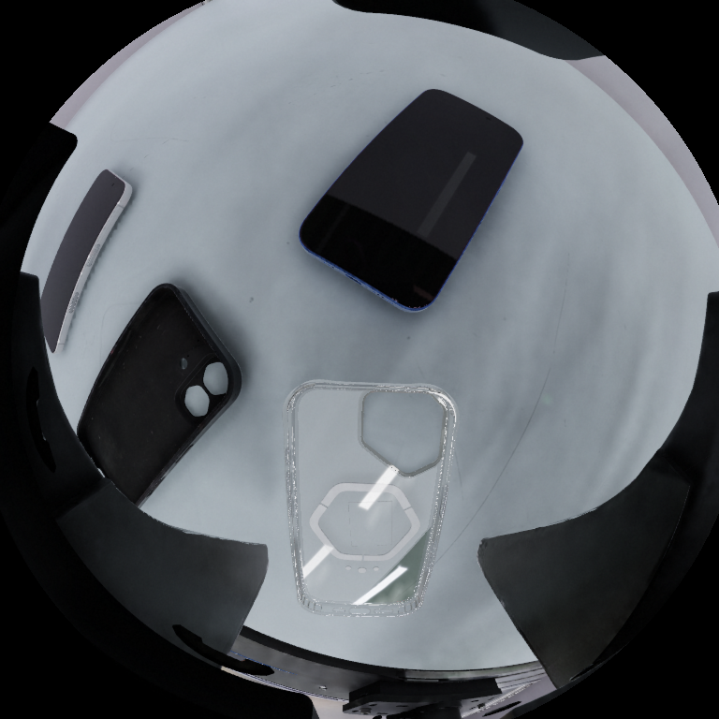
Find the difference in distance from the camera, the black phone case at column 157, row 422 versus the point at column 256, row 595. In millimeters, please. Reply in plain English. It's 51mm farther away.
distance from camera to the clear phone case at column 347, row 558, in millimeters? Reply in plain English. It's roughly 122mm from the lens.
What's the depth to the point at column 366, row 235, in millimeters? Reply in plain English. Approximately 111mm.
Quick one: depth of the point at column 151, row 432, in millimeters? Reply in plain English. Maybe 119mm.
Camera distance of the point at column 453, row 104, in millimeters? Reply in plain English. I'd say 105mm.
